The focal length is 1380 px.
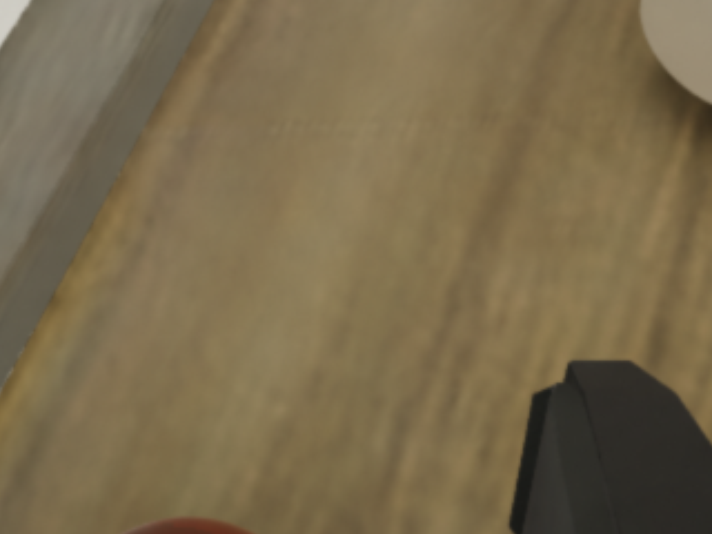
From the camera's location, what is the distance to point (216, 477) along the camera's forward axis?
232 millimetres

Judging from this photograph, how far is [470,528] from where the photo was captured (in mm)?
223

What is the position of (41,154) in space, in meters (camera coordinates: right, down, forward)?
(-0.063, -0.023, 0.275)

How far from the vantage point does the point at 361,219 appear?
0.258 metres

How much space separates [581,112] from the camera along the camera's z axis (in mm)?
267

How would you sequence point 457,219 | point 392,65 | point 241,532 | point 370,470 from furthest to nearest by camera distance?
1. point 392,65
2. point 457,219
3. point 370,470
4. point 241,532

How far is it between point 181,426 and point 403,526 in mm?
43

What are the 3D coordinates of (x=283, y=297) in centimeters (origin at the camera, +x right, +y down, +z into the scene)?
(-1.3, 0.5, 25.1)

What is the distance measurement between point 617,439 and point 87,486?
0.142 m

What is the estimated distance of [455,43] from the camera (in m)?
0.280

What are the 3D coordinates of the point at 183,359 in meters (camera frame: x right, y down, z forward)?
(-0.031, 0.016, 0.246)

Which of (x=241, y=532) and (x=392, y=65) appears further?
(x=392, y=65)

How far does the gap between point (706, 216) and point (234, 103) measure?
0.093 m

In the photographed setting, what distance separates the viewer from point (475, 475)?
228 millimetres

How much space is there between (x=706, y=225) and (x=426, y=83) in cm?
6.1

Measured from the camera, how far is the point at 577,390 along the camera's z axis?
4.55 inches

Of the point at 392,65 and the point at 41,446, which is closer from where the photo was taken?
the point at 41,446

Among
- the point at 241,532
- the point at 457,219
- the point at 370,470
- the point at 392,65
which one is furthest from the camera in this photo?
the point at 392,65

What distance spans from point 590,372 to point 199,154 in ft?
0.543

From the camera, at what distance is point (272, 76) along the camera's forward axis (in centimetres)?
28.0

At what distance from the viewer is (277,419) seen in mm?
237

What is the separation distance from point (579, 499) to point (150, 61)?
207mm

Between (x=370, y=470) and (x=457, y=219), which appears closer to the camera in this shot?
(x=370, y=470)
